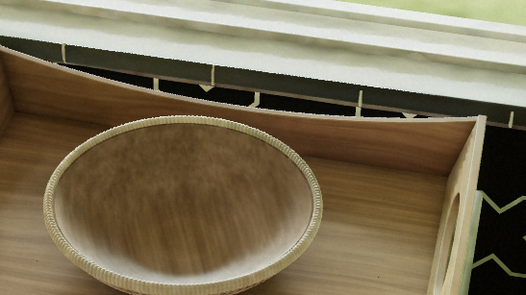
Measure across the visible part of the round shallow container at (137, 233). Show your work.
Real size ≈ 24.9 cm
Opposite edges: (43, 208), (322, 208)
Size in pixels = 322 - 43 = 279 px
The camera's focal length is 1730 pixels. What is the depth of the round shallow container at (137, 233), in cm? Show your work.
Depth = focal length × real size / size in pixels = 1730 × 24.9 / 279 = 154.4 cm
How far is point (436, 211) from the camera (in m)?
1.67
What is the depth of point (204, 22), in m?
1.84
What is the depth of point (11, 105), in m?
1.74
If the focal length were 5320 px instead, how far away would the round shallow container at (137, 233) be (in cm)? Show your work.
Depth = focal length × real size / size in pixels = 5320 × 24.9 / 279 = 474.8 cm
